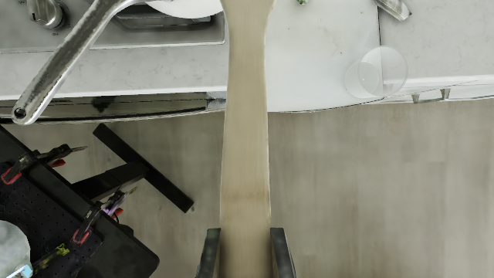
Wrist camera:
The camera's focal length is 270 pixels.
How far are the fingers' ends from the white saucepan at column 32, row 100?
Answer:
266mm
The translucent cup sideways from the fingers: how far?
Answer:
215mm to the right
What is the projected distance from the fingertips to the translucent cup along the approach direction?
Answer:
312mm
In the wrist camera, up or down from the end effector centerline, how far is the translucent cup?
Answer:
18mm up
